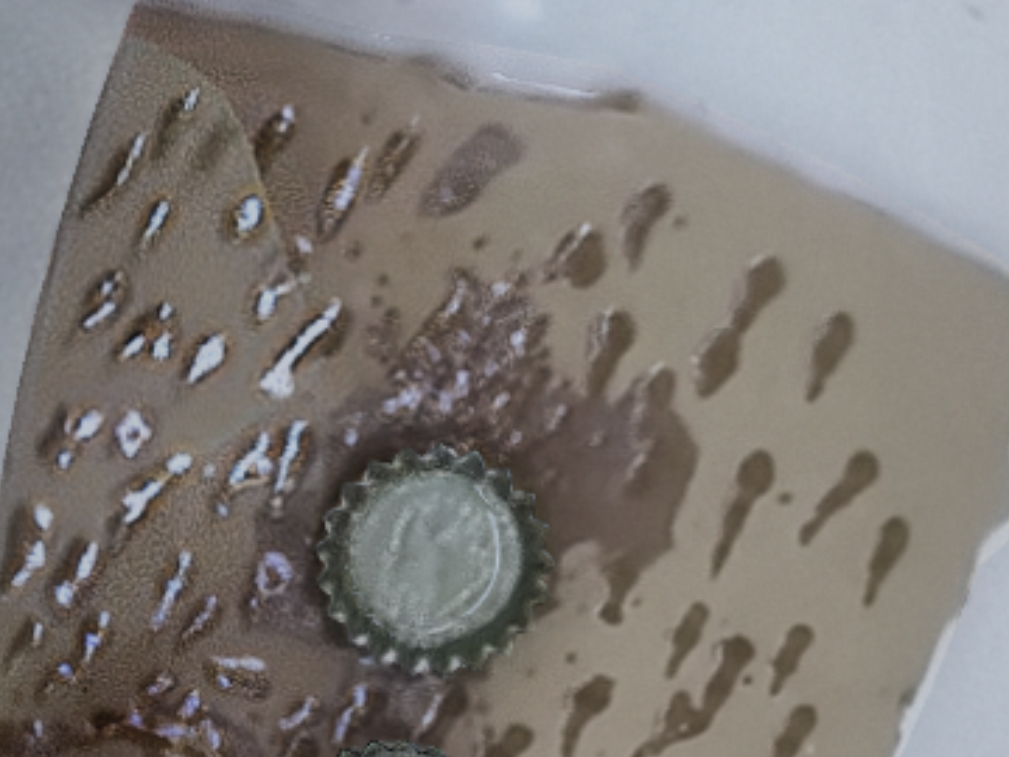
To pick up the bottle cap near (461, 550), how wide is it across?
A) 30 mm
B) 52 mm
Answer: A
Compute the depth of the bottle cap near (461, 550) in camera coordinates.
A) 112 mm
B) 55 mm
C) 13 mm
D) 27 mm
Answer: A
